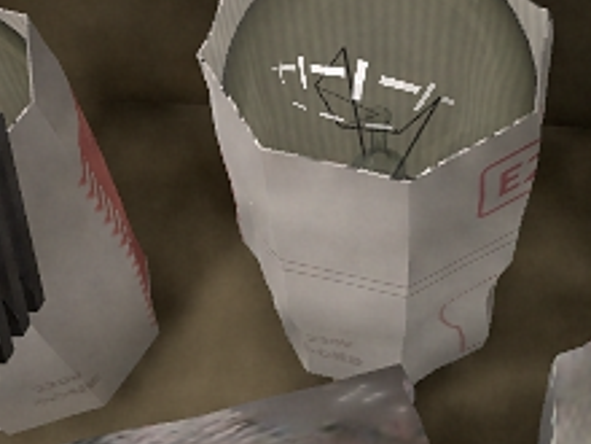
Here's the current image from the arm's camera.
Is the separation between the point at x=479, y=367 and the camera under 200 mm? (Y/N)
=> Y
Is the separation between the point at x=294, y=378 and the camera under 300 mm? (Y/N)
=> Y
Is the separation between the point at x=92, y=442 and the camera under 50 mm? (Y/N)
=> N
